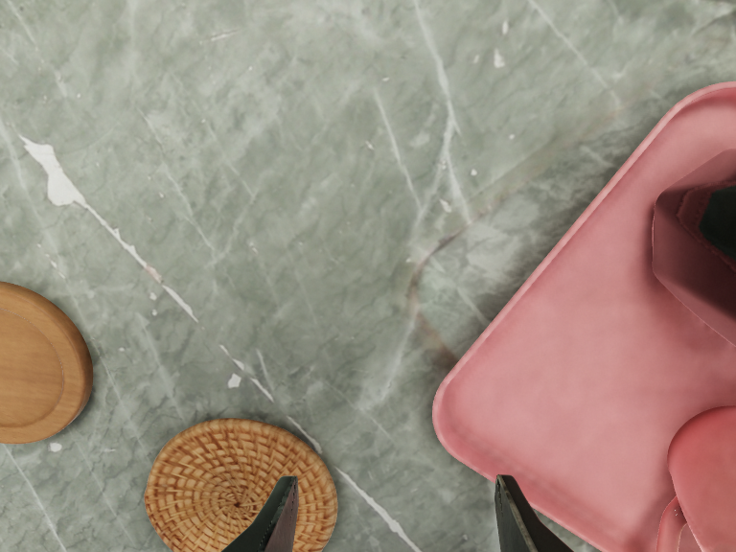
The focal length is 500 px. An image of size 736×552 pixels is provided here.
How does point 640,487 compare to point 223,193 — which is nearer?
point 223,193

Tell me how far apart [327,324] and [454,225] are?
82 millimetres

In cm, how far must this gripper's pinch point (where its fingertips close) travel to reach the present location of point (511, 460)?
12.8

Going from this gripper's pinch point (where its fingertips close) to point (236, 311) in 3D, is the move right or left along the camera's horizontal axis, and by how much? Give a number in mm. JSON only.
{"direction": "left", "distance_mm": 77}

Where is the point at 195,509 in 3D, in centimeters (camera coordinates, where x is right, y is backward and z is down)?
(-9.8, -29.0, 13.3)

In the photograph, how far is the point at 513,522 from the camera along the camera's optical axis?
0.14 metres

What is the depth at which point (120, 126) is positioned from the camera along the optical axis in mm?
237

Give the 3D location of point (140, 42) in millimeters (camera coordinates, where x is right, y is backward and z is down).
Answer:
(-100, -226, -103)

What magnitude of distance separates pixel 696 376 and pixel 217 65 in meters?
0.28

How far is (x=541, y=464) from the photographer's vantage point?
27.2cm

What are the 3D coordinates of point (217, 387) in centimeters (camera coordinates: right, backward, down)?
(-8.1, -27.4, 6.0)

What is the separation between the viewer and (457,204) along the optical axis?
0.24m

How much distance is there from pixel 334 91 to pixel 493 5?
0.254 ft

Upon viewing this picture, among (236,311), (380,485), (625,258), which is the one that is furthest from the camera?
(380,485)

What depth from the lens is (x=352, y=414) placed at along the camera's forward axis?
10.77 inches

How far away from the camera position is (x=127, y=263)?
0.26 metres

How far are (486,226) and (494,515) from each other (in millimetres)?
171

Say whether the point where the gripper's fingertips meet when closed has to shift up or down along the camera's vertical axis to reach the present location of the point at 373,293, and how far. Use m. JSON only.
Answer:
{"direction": "up", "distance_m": 0.072}

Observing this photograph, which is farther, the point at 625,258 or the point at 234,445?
the point at 234,445

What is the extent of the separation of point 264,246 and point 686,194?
0.19 meters

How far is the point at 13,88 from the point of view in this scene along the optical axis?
23.6 centimetres

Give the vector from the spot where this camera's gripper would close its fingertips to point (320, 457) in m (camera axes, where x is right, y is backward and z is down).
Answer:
(-0.036, -0.115, 0.021)

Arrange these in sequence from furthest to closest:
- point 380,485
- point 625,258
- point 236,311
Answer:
point 380,485, point 236,311, point 625,258

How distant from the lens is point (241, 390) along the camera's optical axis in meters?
0.27

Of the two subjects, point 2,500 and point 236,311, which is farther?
point 2,500

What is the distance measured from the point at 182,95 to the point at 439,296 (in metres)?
0.15

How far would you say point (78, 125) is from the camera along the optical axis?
9.39 inches
